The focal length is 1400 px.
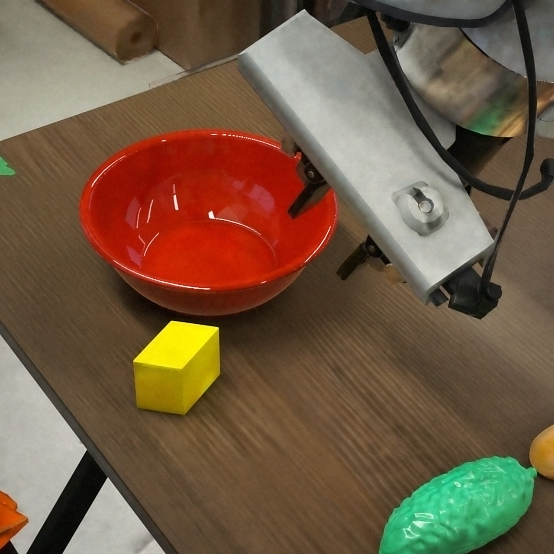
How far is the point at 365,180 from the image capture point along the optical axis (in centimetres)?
59.8

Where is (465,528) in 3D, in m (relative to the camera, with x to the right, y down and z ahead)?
(0.095, 0.127, 0.707)

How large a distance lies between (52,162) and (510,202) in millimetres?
502

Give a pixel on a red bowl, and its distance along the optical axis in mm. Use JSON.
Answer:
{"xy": [146, 215], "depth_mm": 916}

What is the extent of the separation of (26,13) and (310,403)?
5.693ft

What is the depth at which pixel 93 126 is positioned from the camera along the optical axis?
1015mm

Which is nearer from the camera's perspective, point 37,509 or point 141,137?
point 141,137

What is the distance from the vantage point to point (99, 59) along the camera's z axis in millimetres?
2301

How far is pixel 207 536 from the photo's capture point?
73.9cm

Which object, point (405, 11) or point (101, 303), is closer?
point (405, 11)

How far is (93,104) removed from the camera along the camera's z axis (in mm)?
2205

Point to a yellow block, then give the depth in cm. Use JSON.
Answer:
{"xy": [183, 366], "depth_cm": 77.9}

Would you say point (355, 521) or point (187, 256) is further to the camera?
point (187, 256)

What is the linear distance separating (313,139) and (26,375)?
3.981 feet

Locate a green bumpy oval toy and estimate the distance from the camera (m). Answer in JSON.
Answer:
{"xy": [457, 517], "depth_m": 0.705}

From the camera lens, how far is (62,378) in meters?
0.824

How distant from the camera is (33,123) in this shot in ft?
7.092

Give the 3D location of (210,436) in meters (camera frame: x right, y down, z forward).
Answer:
(-0.038, 0.090, 0.792)

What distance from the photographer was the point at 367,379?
0.829 metres

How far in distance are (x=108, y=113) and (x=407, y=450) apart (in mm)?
379
